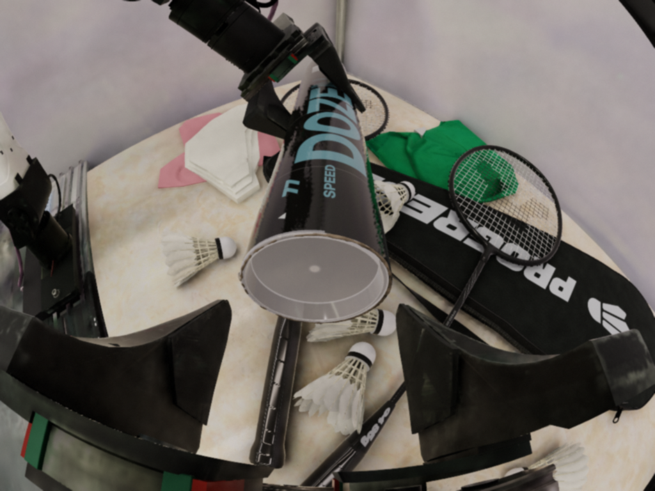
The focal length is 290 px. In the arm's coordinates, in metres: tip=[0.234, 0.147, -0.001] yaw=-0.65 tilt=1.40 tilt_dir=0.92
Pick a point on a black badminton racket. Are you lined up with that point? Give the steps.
Black badminton racket: pixel (488, 249)
Where the gripper would land if lowered straight down: (313, 313)
Error right in the image ~ 0.200 m
Error up in the image ~ 0.119 m
Image right, in the arm's axes = (cos(yaw), sin(yaw)) = (cos(-0.65), sin(-0.65)) = (0.796, -0.605)
Image up, in the arm's axes = (-sin(yaw), cos(yaw)) = (0.605, 0.796)
Move = error right * image right + error up * image up = 0.200 * (0.796, -0.605) + 0.119 * (0.605, 0.796) = (0.231, -0.026) m
New position = tip + move = (0.234, 0.147) + (0.231, -0.026) = (0.465, 0.121) m
Length of the move = sqrt(0.231**2 + (-0.026)**2) = 0.232 m
Lined up (within 0.02 m)? 0.232 >= 0.02, so no
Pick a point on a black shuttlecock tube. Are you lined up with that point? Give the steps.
Black shuttlecock tube: pixel (322, 128)
Where the gripper would land if lowered straight down: (313, 313)
Error right in the image ~ 0.002 m
Error up in the image ~ 0.102 m
Image right, in the arm's axes = (cos(yaw), sin(yaw)) = (cos(-0.65), sin(-0.65)) = (0.796, -0.605)
Image up, in the arm's axes = (-sin(yaw), cos(yaw)) = (0.605, 0.796)
Move = error right * image right + error up * image up = 0.002 * (0.796, -0.605) + 0.102 * (0.605, 0.796) = (0.063, 0.080) m
New position = tip + move = (0.234, 0.147) + (0.063, 0.080) = (0.297, 0.227) m
Length of the move = sqrt(0.063**2 + 0.080**2) = 0.102 m
Lined up (within 0.02 m)? 0.102 >= 0.02, so no
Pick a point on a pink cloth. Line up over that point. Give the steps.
Pink cloth: pixel (175, 168)
Where the gripper would land if lowered straight down: (313, 313)
Error right in the image ~ -0.253 m
Error up in the image ~ 0.300 m
Image right, in the arm's axes = (cos(yaw), sin(yaw)) = (cos(-0.65), sin(-0.65)) = (0.796, -0.605)
Image up, in the arm's axes = (-sin(yaw), cos(yaw)) = (0.605, 0.796)
Move = error right * image right + error up * image up = -0.253 * (0.796, -0.605) + 0.300 * (0.605, 0.796) = (-0.020, 0.392) m
New position = tip + move = (0.234, 0.147) + (-0.020, 0.392) = (0.214, 0.539) m
Length of the move = sqrt((-0.020)**2 + 0.392**2) = 0.393 m
Lined up to begin with (within 0.02 m)? 0.393 >= 0.02, so no
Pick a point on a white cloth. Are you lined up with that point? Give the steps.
White cloth: pixel (214, 145)
Where the gripper would land if lowered straight down: (313, 313)
Error right in the image ~ -0.187 m
Error up in the image ~ 0.342 m
Image right, in the arm's axes = (cos(yaw), sin(yaw)) = (cos(-0.65), sin(-0.65)) = (0.796, -0.605)
Image up, in the arm's axes = (-sin(yaw), cos(yaw)) = (0.605, 0.796)
Move = error right * image right + error up * image up = -0.187 * (0.796, -0.605) + 0.342 * (0.605, 0.796) = (0.058, 0.385) m
New position = tip + move = (0.234, 0.147) + (0.058, 0.385) = (0.292, 0.532) m
Length of the move = sqrt(0.058**2 + 0.385**2) = 0.389 m
Lined up (within 0.02 m)? 0.389 >= 0.02, so no
